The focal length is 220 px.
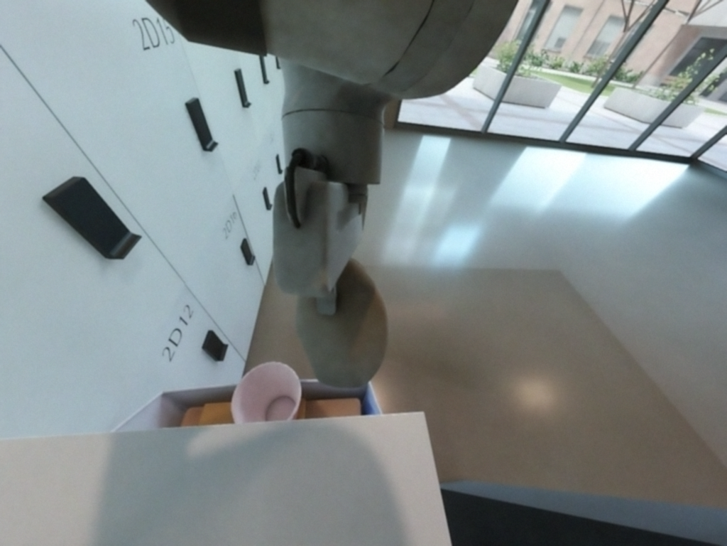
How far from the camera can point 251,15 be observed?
0.08 m

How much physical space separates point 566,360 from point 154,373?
5.200ft

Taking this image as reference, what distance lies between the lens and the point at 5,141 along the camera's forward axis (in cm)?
22.6

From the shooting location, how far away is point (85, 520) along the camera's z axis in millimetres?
144

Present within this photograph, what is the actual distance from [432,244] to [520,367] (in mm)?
858

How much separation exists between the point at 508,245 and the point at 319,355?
72.26 inches

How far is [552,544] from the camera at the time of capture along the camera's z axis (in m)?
0.33

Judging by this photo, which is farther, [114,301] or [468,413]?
[468,413]

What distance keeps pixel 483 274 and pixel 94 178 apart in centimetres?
160.7

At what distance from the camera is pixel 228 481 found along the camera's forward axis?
164 millimetres

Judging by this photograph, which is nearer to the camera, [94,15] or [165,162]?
[94,15]

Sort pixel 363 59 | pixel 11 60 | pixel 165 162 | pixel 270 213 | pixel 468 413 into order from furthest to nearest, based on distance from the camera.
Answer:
1. pixel 270 213
2. pixel 468 413
3. pixel 165 162
4. pixel 11 60
5. pixel 363 59

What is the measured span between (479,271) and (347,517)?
1509mm

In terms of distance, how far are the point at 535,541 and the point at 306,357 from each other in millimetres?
804

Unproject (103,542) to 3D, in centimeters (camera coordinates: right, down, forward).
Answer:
(-16.2, 16.8, 14.0)

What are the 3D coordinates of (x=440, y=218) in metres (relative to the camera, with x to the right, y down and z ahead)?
(0.613, -0.432, 1.787)

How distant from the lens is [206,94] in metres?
0.58

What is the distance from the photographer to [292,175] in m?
0.12

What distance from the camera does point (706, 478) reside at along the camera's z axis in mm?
861

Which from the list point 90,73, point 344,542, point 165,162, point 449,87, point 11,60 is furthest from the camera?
point 165,162

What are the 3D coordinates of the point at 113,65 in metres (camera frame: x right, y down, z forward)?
(-0.375, -0.311, 0.336)

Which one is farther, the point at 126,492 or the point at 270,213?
the point at 270,213

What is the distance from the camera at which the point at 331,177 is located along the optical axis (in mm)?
173
